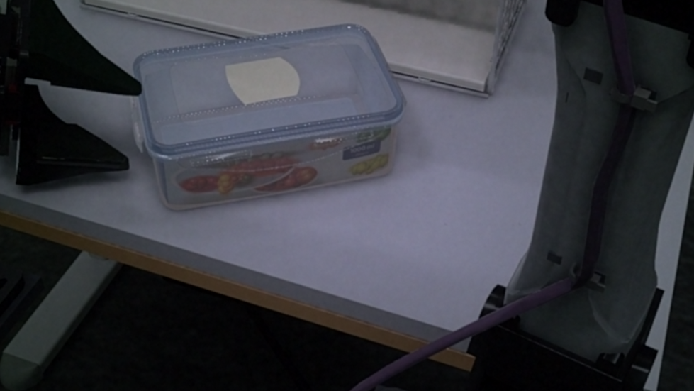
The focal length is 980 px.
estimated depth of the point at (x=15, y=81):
27.1 in
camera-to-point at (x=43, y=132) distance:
29.5 in
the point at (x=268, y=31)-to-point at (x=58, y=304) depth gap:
21.3 in
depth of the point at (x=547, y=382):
19.2 in
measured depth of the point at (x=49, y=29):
27.4 in
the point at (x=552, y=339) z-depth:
18.5 in
